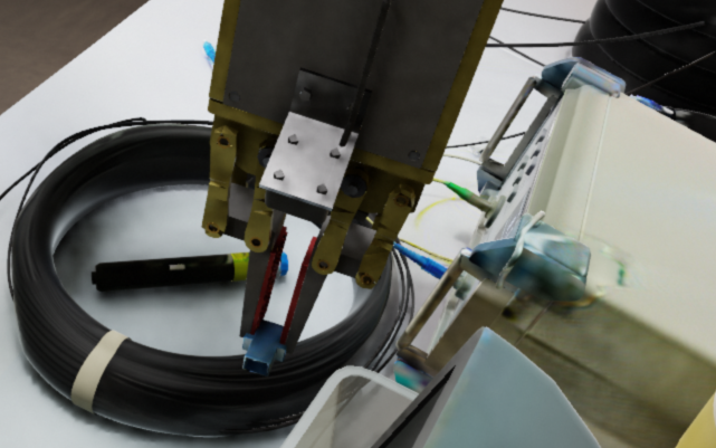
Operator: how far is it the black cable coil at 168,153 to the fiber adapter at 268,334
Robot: Approximately 36.8 cm.
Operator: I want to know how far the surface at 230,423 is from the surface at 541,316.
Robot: Approximately 21.5 cm.
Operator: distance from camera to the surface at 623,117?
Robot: Approximately 61.2 cm.
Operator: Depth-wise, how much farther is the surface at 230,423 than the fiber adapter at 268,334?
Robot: Approximately 14.4 cm.
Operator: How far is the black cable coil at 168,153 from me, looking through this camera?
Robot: Approximately 71.4 cm.
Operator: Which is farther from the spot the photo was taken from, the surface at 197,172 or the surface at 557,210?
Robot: The surface at 197,172.
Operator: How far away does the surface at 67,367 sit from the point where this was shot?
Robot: Approximately 51.8 cm.
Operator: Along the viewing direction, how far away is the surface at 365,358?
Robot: Approximately 60.1 cm.
